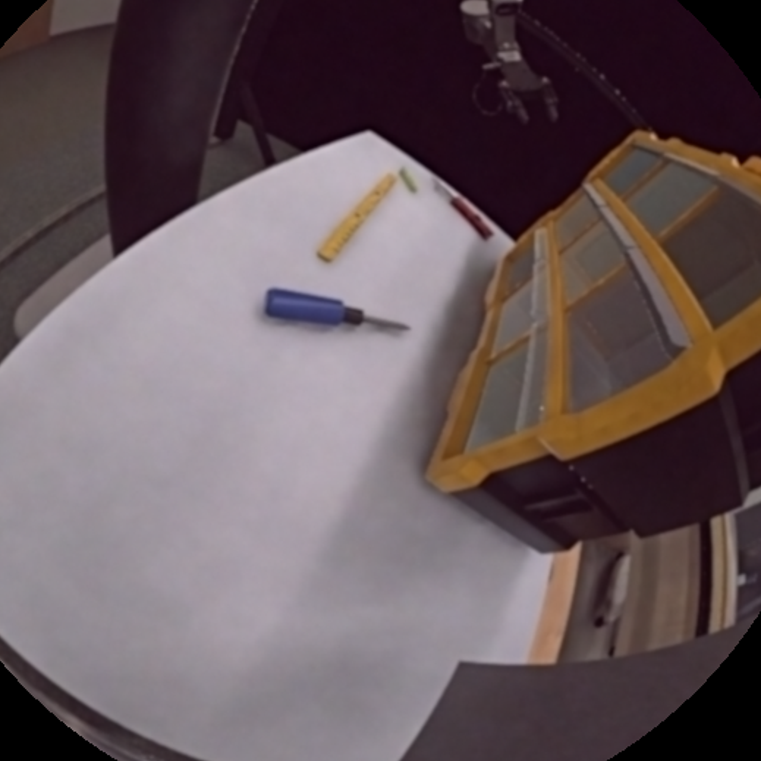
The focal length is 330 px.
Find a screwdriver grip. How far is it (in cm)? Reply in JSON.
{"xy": [280, 304], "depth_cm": 22.9}
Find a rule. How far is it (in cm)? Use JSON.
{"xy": [342, 236], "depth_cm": 31.4}
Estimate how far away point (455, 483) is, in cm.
20.7
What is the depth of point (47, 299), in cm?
44.5
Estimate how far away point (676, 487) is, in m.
0.114
